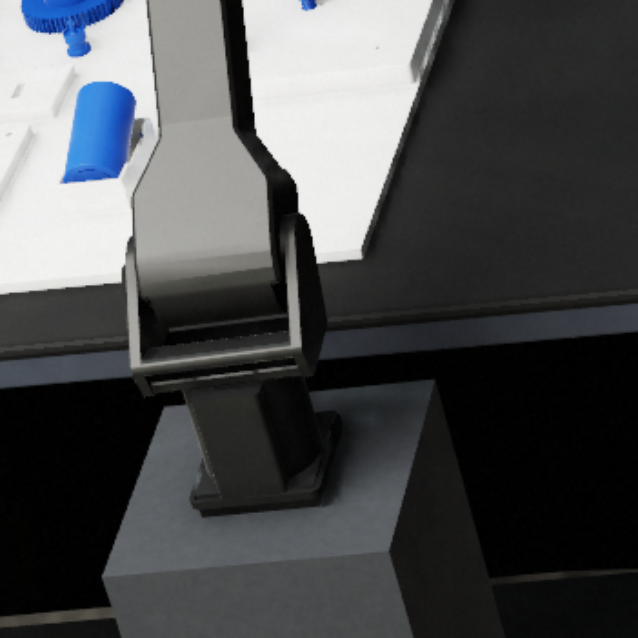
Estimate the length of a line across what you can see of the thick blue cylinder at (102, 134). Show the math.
Physical span: about 3.3 cm
Opposite edges: (71, 129), (130, 139)
Span in pixels = sqrt((130 - 71)^2 + (139 - 129)^2) = 60 px
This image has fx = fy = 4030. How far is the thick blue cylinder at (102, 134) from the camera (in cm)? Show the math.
Distance = focal length * physical span / span in pixels = 4030 * 3.3 / 60 = 221.7 cm
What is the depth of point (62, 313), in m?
2.105
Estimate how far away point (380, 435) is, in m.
1.934
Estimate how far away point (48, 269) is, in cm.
213.6
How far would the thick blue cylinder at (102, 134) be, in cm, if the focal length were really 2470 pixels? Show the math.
Distance = focal length * physical span / span in pixels = 2470 * 3.3 / 60 = 135.8 cm
